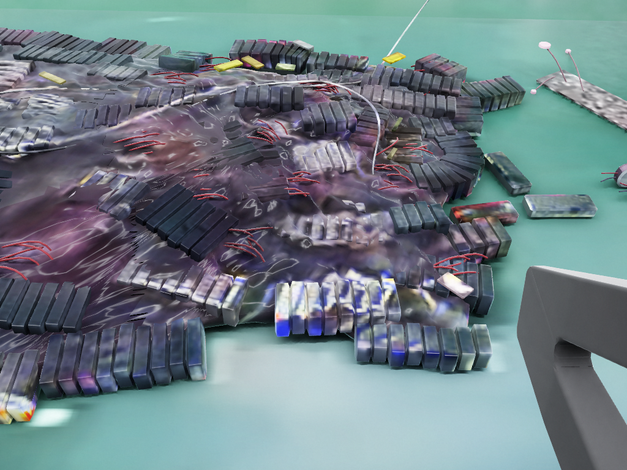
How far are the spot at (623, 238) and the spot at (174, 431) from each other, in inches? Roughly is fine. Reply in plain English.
The 3D distance between the spot at (623, 238) and the spot at (174, 431) comes to 7 in.

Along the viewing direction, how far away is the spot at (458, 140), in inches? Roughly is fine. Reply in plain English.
From where the picture was taken, the spot at (458, 140) is about 10 in away.

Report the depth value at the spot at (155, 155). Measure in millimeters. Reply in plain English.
The z-distance from the camera to the spot at (155, 155) is 213 mm.

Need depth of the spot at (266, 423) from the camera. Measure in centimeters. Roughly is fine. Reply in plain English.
In this image, the depth of the spot at (266, 423) is roughly 16 cm.

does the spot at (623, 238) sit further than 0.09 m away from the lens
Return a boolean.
true

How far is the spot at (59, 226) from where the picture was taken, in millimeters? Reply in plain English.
Relative to the camera, the spot at (59, 226) sits at a depth of 188 mm.

